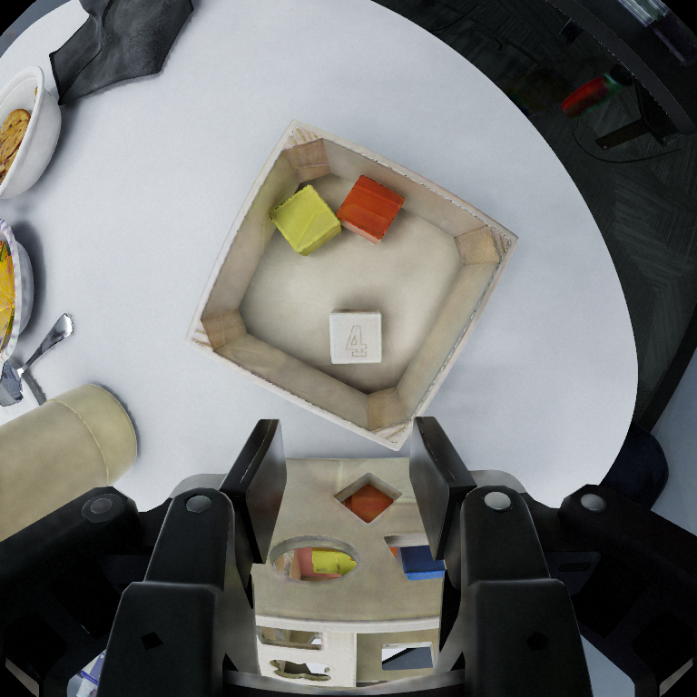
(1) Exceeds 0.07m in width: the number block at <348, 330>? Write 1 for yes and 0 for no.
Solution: 0
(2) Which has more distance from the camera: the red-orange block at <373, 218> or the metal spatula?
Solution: the metal spatula
